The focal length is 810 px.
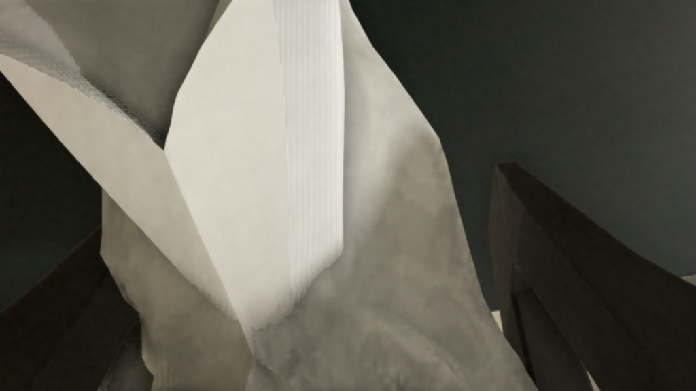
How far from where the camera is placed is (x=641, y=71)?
14.3 cm

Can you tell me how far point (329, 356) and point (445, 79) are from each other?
0.10 metres

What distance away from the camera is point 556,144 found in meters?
0.15

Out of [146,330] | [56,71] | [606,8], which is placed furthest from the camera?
[606,8]

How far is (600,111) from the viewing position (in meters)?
0.15

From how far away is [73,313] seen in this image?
76 millimetres

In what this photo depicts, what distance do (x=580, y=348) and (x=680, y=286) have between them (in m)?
0.01

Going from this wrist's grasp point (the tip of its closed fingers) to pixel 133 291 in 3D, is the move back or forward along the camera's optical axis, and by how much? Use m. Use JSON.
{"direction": "back", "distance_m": 0.053}

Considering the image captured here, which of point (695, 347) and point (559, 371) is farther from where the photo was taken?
point (559, 371)

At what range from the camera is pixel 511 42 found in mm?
140

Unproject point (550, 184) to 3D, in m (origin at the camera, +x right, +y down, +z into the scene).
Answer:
(0.038, -0.002, 0.152)

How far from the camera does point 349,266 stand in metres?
0.06

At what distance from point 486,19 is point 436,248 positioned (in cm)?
8.3

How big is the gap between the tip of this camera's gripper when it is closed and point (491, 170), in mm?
45

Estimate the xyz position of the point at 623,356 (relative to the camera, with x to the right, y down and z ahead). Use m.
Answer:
(0.023, 0.014, 0.069)

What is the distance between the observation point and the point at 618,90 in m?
0.14

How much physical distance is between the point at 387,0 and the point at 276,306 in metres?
0.09

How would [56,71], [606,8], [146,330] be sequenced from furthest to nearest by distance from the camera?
[606,8] > [146,330] > [56,71]

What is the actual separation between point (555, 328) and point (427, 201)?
4.7 centimetres

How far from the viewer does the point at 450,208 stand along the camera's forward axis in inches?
2.62

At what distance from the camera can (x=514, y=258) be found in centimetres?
10.2

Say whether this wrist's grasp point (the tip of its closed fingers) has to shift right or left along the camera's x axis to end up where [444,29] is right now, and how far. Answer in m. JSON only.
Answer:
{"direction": "right", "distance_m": 0.019}

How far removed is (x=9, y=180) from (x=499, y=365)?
0.11 metres

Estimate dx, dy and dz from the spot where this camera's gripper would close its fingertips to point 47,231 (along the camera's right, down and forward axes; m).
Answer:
(-0.054, 0.005, 0.035)

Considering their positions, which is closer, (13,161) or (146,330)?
(146,330)

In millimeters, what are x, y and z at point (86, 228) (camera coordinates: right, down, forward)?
(-49, 6, 151)

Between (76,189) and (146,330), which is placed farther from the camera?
(76,189)
